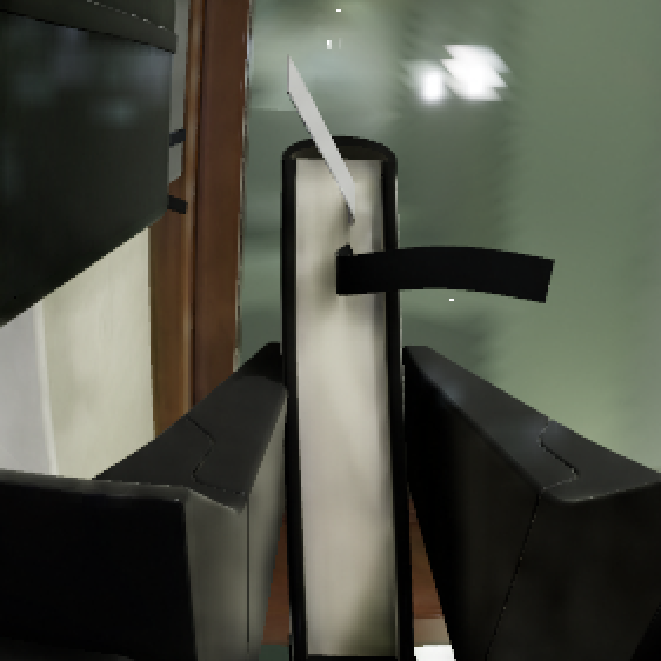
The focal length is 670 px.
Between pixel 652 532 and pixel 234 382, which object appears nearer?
pixel 652 532

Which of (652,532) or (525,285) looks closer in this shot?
(652,532)

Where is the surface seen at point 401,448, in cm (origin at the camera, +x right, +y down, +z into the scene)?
(0.9, 1.5, 8.7)

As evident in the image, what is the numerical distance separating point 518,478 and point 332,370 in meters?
0.032

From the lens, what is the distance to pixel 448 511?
3.36 inches

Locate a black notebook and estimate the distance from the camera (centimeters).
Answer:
(55, 102), 10.0 centimeters

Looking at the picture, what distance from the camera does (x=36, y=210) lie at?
99mm

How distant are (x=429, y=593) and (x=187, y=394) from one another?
0.181 meters

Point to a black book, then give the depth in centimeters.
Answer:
(372, 575), 8.7 centimeters

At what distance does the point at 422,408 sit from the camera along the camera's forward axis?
9.5 cm

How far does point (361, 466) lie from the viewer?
0.290 ft

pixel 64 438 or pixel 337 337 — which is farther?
pixel 64 438

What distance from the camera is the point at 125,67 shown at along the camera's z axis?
0.135 metres

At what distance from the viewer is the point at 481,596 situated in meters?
0.075

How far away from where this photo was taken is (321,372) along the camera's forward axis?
9.0 cm

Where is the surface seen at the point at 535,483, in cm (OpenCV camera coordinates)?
(2.0, 1.5, 6.3)

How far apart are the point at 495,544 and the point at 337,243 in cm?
4.5

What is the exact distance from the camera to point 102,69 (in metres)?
0.120

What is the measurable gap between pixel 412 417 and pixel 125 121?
0.303ft
